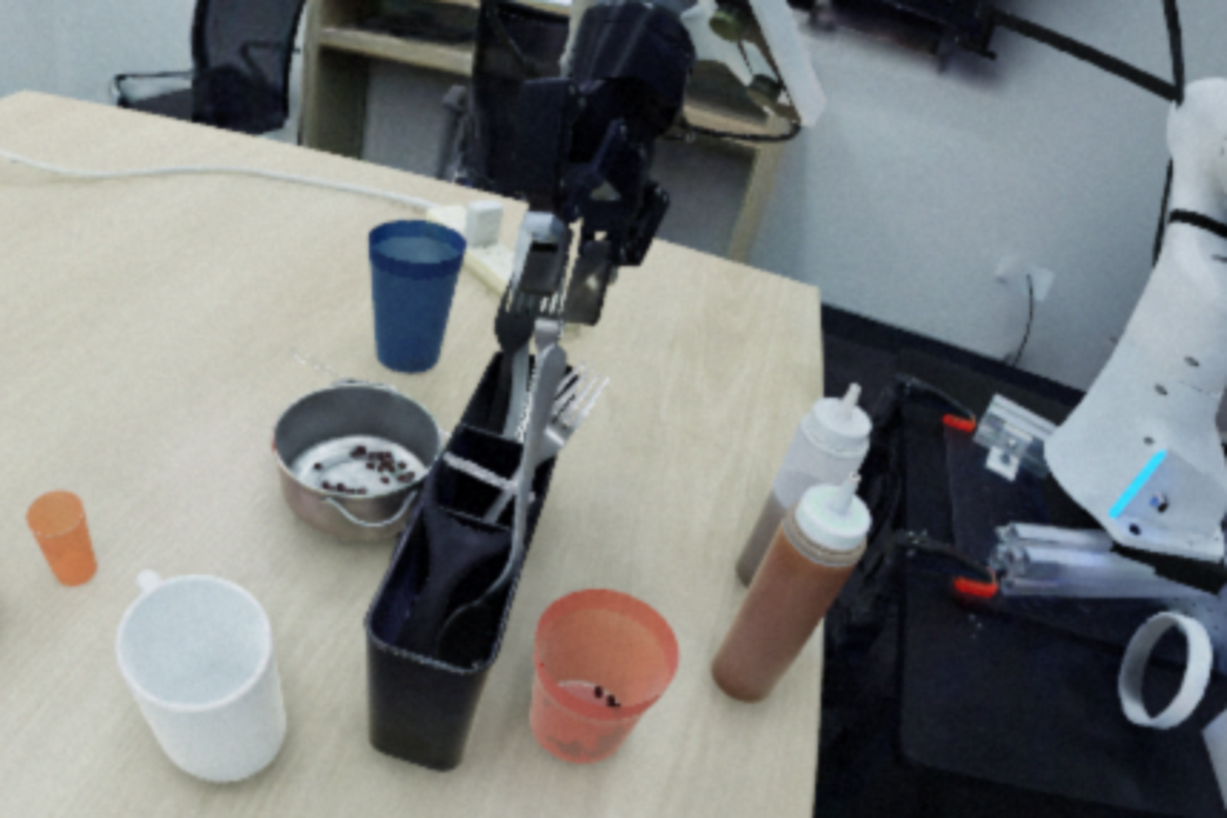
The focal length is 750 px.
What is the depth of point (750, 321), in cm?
87.0
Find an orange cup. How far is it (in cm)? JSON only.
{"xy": [573, 659], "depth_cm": 41.5}
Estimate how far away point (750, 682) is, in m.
0.418
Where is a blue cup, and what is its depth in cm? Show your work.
Location: (439, 250)
Edge pixels: (417, 220), (417, 371)
Span in the image = 371 - 220 = 151 px
Real span ≈ 13.6 cm
Depth = focal length * real span / span in the image = 750 * 13.6 / 151 = 67.5 cm
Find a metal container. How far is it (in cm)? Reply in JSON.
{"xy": [316, 413], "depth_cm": 53.8}
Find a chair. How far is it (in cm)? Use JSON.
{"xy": [235, 70], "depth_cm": 193.2}
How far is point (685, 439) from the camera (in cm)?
65.6
